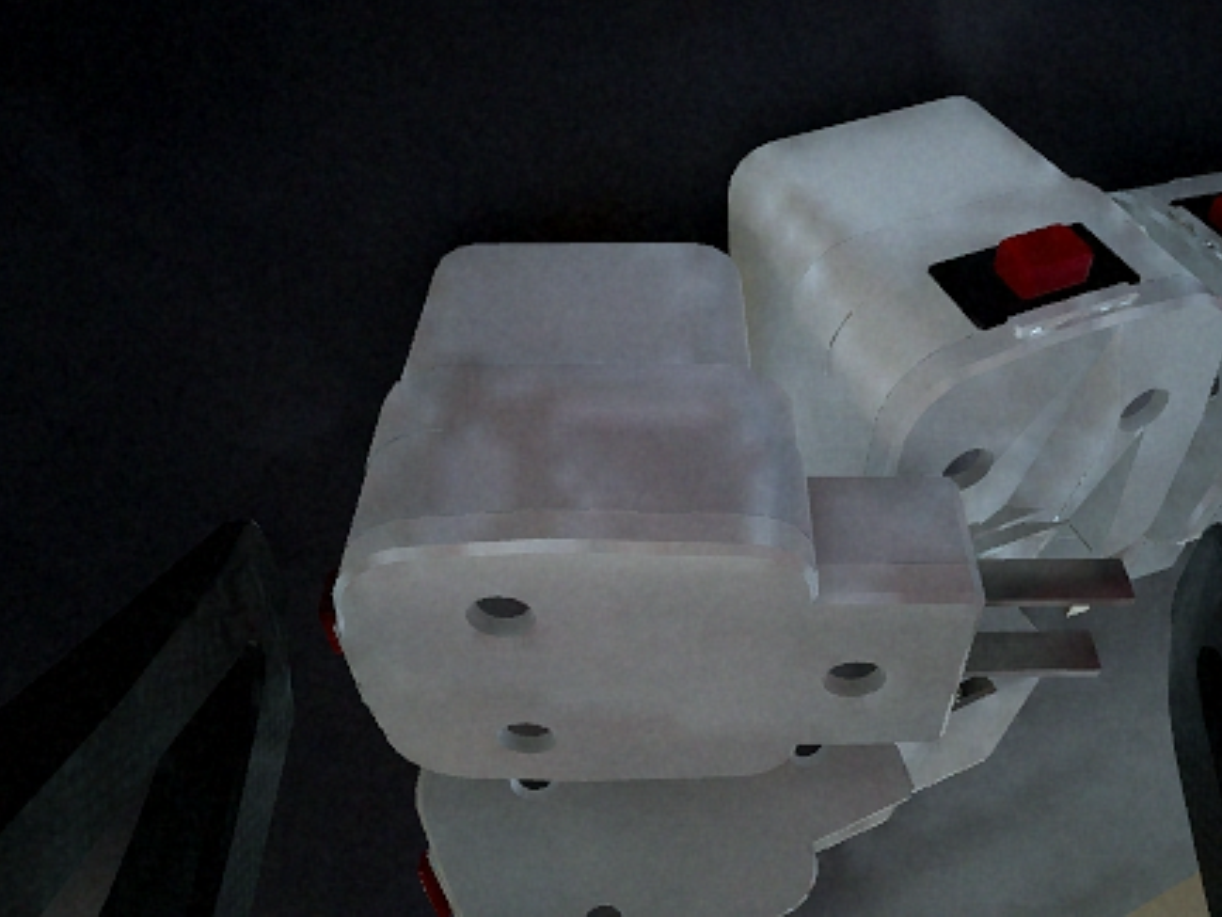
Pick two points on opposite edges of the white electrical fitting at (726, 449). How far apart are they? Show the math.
Physical size ~ 5.8 cm
Opposite edges: (726, 254), (726, 775)
Apparent size = 775 - 254 = 521 px
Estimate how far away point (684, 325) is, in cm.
11.6
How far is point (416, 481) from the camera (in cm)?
9.8
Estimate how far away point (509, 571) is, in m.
0.094
